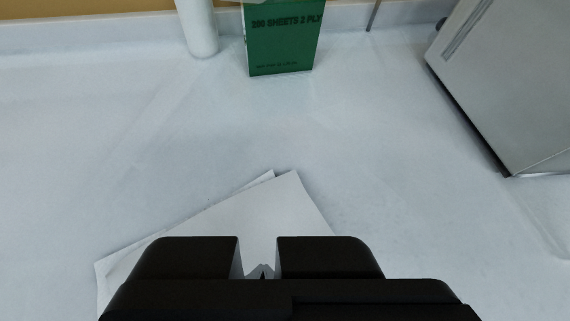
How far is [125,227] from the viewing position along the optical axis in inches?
9.82

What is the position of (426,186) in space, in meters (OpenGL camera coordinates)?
(0.175, -0.032, -0.303)

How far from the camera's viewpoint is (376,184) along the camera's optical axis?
30.0 cm

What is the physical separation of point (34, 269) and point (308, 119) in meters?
0.375

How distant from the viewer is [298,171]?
30.1 cm

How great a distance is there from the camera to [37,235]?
0.779ft

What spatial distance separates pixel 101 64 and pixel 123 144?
8.31 inches

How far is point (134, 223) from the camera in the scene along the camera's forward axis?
252 mm

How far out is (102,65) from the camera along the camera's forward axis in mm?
381

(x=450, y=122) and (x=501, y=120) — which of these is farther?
(x=450, y=122)

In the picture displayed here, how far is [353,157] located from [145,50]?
0.438m

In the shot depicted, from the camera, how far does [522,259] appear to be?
0.269 m

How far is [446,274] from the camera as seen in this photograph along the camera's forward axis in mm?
255

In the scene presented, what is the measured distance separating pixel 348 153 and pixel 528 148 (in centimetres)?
19.1

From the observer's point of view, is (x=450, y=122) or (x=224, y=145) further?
(x=450, y=122)

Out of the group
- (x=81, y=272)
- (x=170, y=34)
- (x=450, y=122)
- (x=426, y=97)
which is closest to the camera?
(x=81, y=272)

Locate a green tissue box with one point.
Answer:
(267, 20)

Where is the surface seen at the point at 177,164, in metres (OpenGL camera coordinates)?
(-0.149, -0.005, -0.293)
